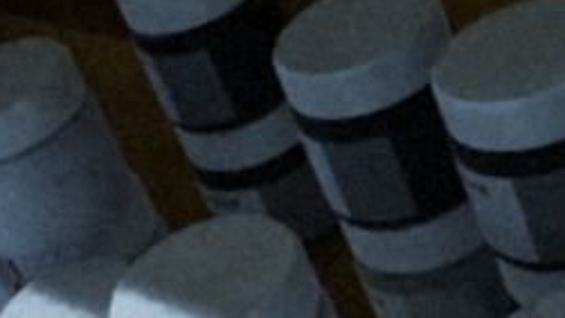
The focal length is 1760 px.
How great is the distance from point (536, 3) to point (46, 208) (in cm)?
15.9

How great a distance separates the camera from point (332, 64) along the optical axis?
45.0cm

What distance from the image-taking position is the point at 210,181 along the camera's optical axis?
563mm

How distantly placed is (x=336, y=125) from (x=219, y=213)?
12.4 cm

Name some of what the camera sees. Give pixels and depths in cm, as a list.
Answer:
- paint jar (30,206): 51.0 cm

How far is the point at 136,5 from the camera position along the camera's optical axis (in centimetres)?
52.8

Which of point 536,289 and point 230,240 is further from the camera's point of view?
point 536,289

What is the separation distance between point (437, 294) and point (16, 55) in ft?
0.475

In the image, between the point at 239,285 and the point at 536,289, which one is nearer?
the point at 239,285

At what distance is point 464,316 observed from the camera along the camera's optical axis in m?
0.485

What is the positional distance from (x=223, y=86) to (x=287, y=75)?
8.2cm

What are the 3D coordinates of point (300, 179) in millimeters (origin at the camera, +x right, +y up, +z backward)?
(6, -6, -559)

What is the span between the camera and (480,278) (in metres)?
0.481

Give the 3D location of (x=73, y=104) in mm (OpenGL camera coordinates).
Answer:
(-61, 16, -509)

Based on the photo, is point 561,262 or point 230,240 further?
point 561,262

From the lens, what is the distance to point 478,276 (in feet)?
1.576

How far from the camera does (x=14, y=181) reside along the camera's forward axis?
0.505 meters

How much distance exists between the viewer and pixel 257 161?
552 millimetres
